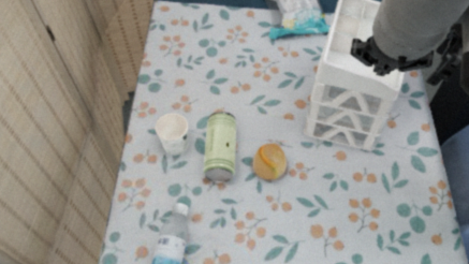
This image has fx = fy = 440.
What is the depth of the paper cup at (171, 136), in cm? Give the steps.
True size ≈ 8.9 cm
Endpoints: (171, 114), (171, 154)
Size in the image = 154 - 114 = 40 px
Depth = focal length * true size / size in the image = 440 * 8.9 / 40 = 97.9 cm
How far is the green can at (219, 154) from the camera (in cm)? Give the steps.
True size ≈ 15.5 cm
Endpoints: (218, 182), (221, 111)
Size in the image = sqrt((221 - 218)^2 + (182 - 111)^2) = 71 px
Depth = focal length * true size / size in the image = 440 * 15.5 / 71 = 96.1 cm
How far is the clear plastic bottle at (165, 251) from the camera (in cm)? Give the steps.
True size ≈ 5.4 cm
Endpoints: (155, 249), (183, 256)
Size in the image = sqrt((183 - 155)^2 + (256 - 249)^2) = 29 px
Depth = focal length * true size / size in the image = 440 * 5.4 / 29 = 81.9 cm
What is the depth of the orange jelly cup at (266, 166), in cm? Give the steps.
True size ≈ 8.4 cm
Endpoints: (256, 177), (283, 150)
Size in the image = sqrt((283 - 256)^2 + (177 - 150)^2) = 38 px
Depth = focal length * true size / size in the image = 440 * 8.4 / 38 = 97.3 cm
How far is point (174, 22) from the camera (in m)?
1.217
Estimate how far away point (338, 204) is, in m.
0.932
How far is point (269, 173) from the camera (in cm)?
94.1
